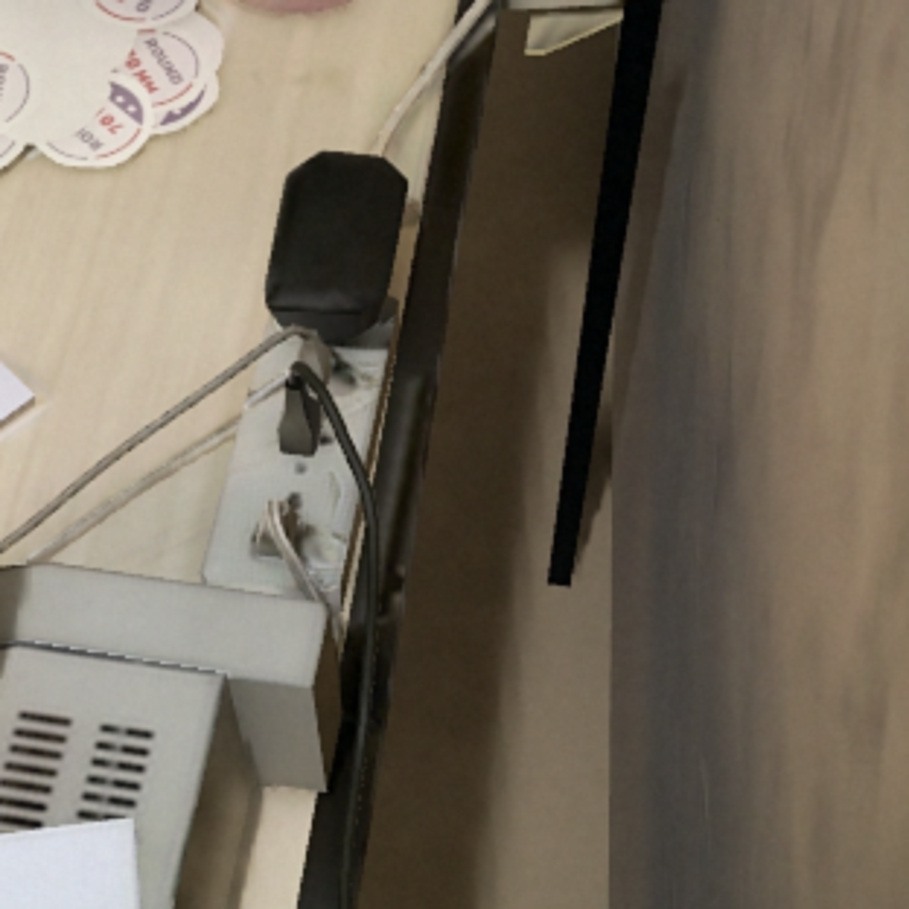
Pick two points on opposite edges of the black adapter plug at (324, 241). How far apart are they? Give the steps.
Actual size ≈ 5.8 cm
Edges: (274, 232), (396, 255)
Size in pixels = √((396 − 274)² + (255 − 232)²) = 124 px
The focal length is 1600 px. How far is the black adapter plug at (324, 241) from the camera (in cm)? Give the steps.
Depth = focal length × actual size ÷ size in pixels = 1600 × 5.8 ÷ 124 = 74.8 cm
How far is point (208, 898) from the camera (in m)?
0.603
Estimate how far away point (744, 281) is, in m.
0.813
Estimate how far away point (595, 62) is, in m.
1.867
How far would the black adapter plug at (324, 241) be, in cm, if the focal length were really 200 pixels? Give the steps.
Depth = focal length × actual size ÷ size in pixels = 200 × 5.8 ÷ 124 = 9.4 cm
